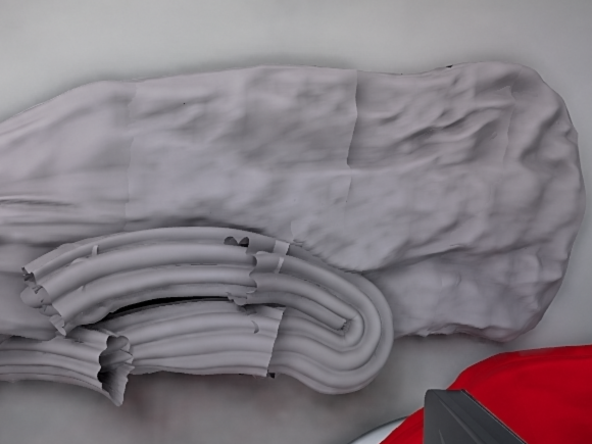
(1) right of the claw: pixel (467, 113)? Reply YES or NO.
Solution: YES
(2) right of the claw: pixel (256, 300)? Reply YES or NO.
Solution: YES
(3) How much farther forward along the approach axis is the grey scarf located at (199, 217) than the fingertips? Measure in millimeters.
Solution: Estimated 146 millimeters.
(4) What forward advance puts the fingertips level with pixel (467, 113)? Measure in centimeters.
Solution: Around 16.6 centimeters forward.
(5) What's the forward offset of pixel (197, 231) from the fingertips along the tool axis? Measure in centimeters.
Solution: 14.1 centimeters.
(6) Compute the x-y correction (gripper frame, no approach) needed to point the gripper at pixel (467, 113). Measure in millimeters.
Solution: Move the gripper 116 millimeters right and 74 millimeters up.
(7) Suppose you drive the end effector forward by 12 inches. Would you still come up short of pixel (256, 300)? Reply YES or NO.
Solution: NO
